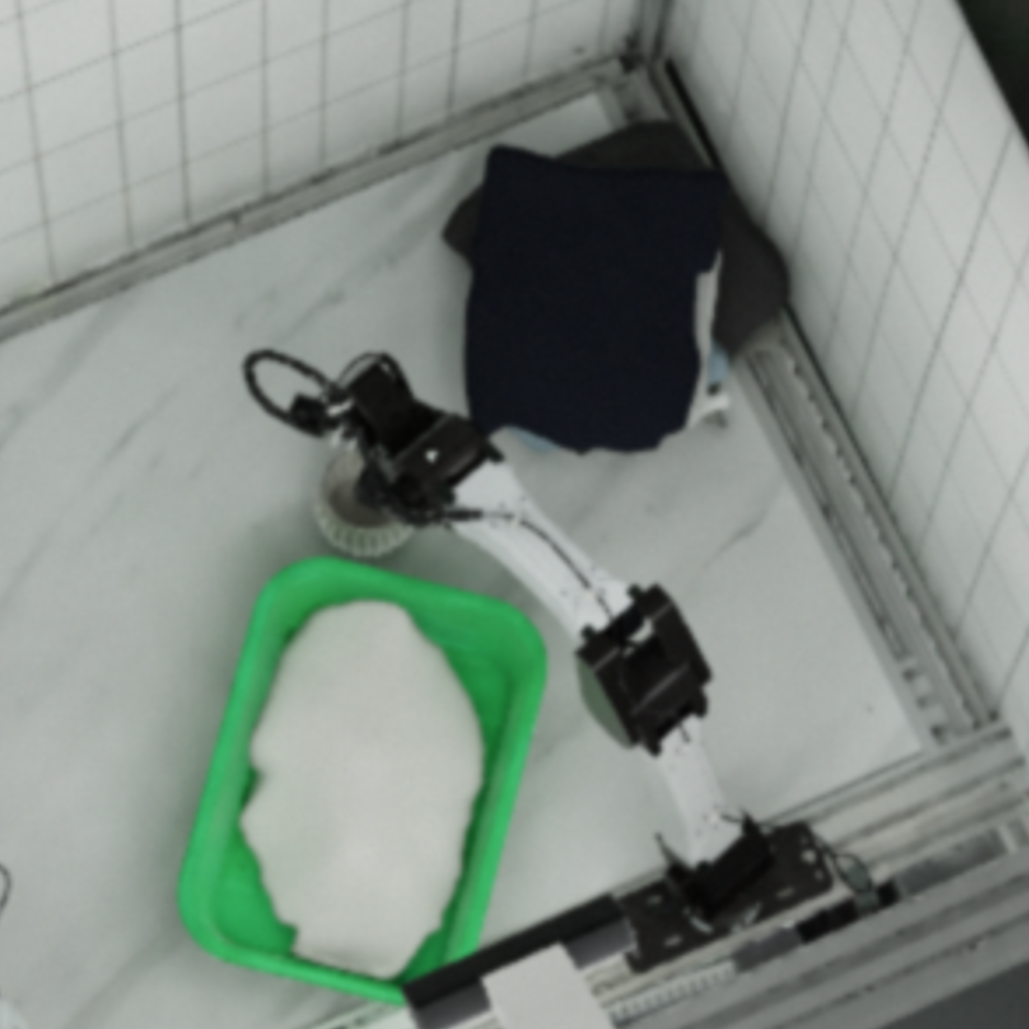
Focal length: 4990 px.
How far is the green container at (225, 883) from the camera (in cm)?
446.6
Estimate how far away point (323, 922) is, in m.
4.396
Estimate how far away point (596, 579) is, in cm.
407.6
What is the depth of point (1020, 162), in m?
3.665
